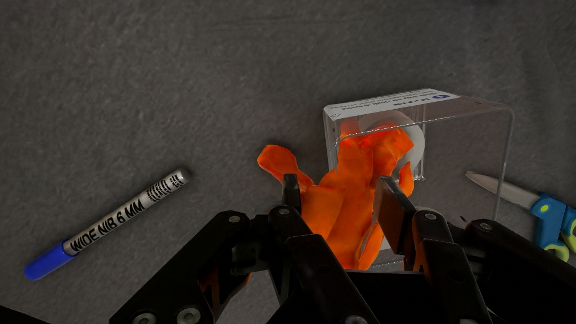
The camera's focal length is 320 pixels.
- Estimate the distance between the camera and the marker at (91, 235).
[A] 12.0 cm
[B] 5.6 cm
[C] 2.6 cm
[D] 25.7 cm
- D
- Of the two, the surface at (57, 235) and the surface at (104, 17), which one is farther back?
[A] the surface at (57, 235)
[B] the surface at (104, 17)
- A
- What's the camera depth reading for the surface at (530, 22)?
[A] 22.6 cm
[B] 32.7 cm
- A
